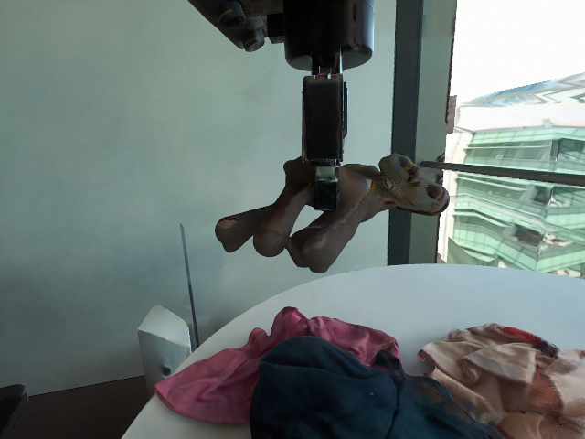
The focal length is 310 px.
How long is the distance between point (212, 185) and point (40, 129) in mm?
643

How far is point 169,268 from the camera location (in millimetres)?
1371

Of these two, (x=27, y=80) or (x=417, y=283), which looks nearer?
(x=417, y=283)

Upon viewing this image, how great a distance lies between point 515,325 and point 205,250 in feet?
3.807

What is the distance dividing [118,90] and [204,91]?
0.313 metres

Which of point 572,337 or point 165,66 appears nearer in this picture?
point 572,337

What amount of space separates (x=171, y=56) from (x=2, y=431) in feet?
3.992

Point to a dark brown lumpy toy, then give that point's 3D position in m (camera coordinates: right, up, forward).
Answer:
(327, 240), at (0.023, -0.014, 0.205)

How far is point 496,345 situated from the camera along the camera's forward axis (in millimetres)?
395

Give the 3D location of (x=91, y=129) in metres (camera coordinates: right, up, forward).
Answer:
(-0.765, 0.343, 1.180)

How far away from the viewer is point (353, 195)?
268mm

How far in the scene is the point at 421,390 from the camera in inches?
12.33

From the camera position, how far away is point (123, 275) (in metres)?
1.333

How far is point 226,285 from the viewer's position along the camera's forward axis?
4.758 ft

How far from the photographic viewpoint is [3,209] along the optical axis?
3.857 ft

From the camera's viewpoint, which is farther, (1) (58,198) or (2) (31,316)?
(2) (31,316)

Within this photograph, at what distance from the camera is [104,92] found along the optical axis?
1.161 m

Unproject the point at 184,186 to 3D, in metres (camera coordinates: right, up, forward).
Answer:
(-0.456, 0.140, 1.303)
